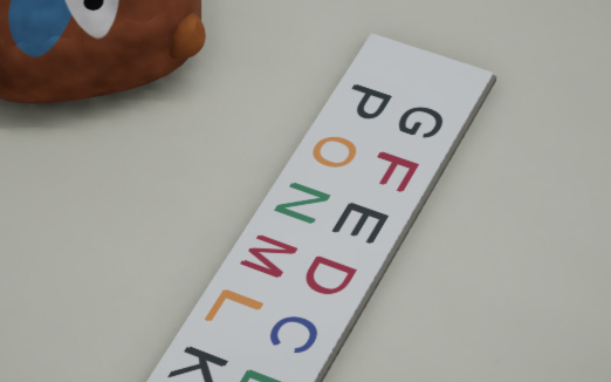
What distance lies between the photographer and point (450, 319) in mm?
703

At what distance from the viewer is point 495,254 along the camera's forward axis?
0.721m

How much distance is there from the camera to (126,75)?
754mm

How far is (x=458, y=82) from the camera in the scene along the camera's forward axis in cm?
77.1

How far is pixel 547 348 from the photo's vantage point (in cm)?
69.4

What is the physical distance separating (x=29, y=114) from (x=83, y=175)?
3.8 cm

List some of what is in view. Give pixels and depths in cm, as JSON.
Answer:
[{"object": "brown plush toy", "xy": [25, 24], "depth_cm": 73.9}]

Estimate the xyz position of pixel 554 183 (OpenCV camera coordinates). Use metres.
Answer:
(0.090, -0.003, 0.743)

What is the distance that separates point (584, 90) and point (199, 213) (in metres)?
0.155

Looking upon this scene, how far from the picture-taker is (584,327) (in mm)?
700

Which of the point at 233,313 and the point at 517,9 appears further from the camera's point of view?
the point at 517,9

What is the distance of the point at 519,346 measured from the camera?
69.5 centimetres

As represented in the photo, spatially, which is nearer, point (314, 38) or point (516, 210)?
point (516, 210)

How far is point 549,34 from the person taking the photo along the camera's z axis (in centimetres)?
79.3

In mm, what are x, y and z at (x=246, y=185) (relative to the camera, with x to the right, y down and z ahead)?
(-22, -2, 744)

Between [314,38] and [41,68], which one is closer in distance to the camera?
[41,68]

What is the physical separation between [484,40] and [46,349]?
0.216 metres

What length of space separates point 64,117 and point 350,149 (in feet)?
0.358
